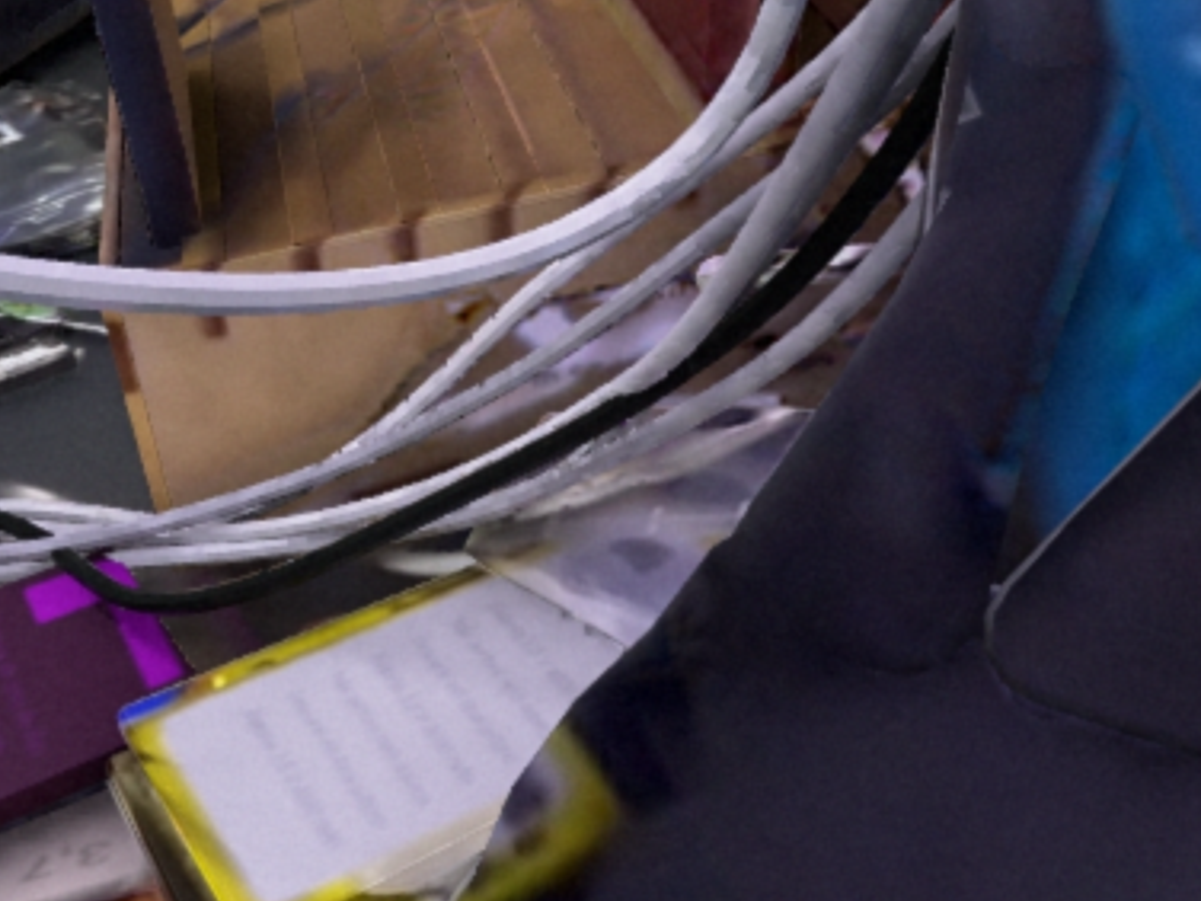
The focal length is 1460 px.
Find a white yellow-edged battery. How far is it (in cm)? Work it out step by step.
Pixel: (368, 714)
Opposite edges: (182, 842), (588, 626)
Apparent size = √((588 − 182)² + (842 − 626)²) = 460 px
True size ≈ 6.4 cm
Depth = focal length × true size ÷ apparent size = 1460 × 6.4 ÷ 460 = 20.3 cm
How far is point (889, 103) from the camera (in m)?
0.168
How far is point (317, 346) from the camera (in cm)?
25.4
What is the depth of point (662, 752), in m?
0.088
